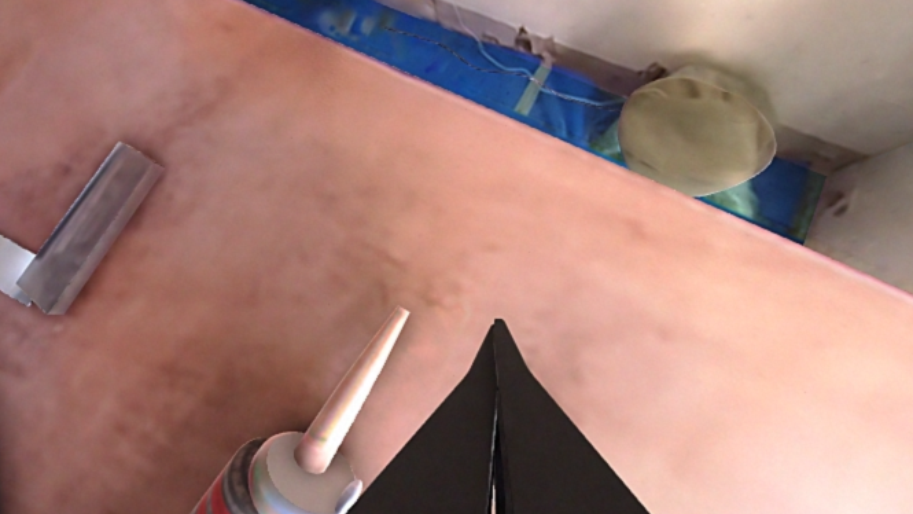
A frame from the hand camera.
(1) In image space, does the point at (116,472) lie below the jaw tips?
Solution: Yes.
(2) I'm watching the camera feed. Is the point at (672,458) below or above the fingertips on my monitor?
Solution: Below.
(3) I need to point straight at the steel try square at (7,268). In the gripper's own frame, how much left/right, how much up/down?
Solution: Left 0.294m, down 0.024m.
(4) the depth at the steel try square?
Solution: About 0.196m.
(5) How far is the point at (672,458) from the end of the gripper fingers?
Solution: About 0.121m.
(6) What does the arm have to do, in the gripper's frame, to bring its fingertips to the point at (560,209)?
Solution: Right 0.035m, up 0.011m, forward 0.090m.
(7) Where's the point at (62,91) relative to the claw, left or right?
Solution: Left.
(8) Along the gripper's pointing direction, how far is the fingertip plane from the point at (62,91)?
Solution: About 0.136m.
